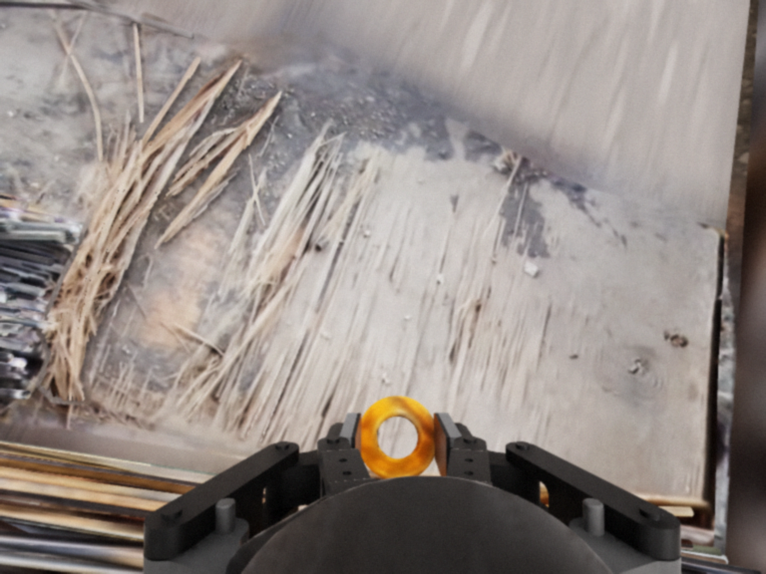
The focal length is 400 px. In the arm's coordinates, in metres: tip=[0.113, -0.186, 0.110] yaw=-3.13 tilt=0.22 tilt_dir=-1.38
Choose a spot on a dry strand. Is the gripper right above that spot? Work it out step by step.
Dry strand: at (101, 157)
Going straight down, the gripper lands at: (398, 415)
Error right in the image ≈ -0.302 m
Error up in the image ≈ 0.249 m
Image right, in the arm's axes = (cos(yaw), sin(yaw)) = (cos(-3.13), sin(-3.13)) = (-1.000, -0.012)
Image up, in the arm's axes = (-sin(yaw), cos(yaw)) = (0.012, -1.000)
Move = error right × image right + error up × image up = -0.302 × (-1.000, -0.012) + 0.249 × (0.012, -1.000) = (0.305, -0.245) m
New position = tip + move = (0.113, -0.186) + (0.305, -0.245) = (0.418, -0.431) m
Distance to move = √(0.305² + (-0.245)²) = 0.391 m
Lined up (within 0.02 m)? 0.391 ≥ 0.02, so no
